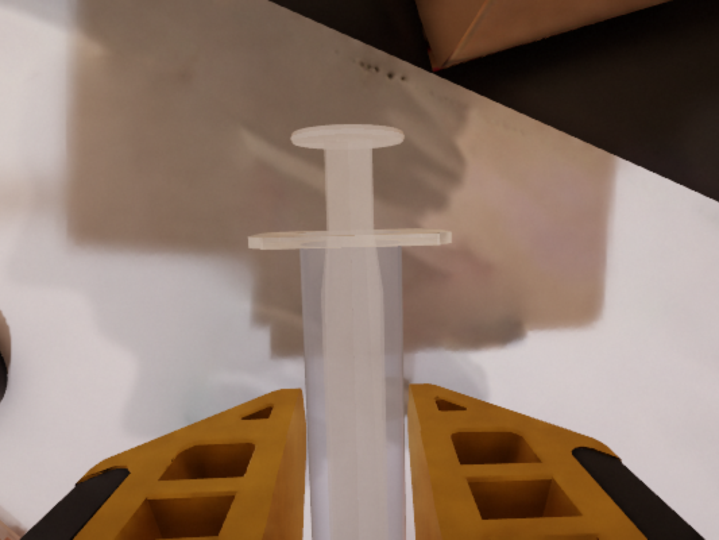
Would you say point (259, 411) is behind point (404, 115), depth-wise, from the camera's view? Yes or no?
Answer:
no
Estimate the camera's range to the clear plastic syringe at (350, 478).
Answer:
7.9 cm
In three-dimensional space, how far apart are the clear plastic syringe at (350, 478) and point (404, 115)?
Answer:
9.8 cm
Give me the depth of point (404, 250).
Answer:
13.9 cm
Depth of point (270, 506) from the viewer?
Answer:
5.4 cm
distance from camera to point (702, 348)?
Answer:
14.4 cm
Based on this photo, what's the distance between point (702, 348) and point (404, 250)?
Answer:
9.8 cm
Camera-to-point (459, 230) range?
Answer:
13.9 cm
